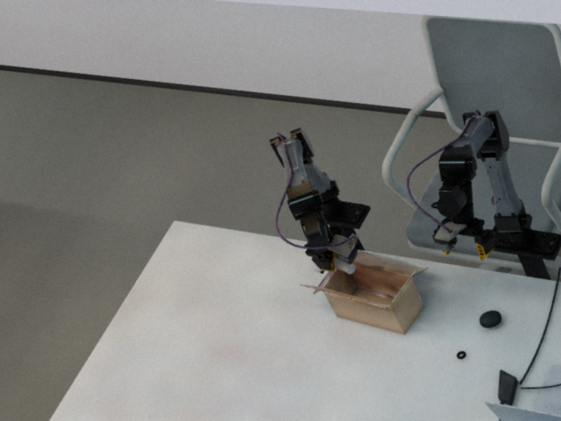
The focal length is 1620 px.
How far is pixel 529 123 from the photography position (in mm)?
4990

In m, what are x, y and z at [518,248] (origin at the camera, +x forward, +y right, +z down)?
(4.398, 0.649, 0.104)

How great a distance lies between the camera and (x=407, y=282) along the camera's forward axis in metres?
4.26

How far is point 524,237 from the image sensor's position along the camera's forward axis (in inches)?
171.98

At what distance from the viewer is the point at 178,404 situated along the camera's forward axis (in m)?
4.50

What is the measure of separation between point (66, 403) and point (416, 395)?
1.07m

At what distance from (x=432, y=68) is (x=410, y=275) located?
0.93m

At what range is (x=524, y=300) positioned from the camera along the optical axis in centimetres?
429.6

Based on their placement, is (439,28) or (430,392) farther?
(439,28)

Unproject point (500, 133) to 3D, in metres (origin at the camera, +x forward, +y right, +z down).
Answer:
(4.135, 0.561, -0.197)

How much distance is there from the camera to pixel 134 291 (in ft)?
15.98

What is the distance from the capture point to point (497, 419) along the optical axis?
4073 mm

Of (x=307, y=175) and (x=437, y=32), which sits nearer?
(x=307, y=175)

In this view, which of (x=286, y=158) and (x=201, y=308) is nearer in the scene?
(x=286, y=158)

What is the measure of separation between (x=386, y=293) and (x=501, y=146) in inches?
22.67

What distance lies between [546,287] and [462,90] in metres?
0.95

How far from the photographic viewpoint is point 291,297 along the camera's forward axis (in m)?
4.61

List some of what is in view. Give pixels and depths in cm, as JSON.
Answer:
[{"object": "black hub", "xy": [508, 392], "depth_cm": 408.5}, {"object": "cardboard box", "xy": [388, 290], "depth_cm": 444.8}]
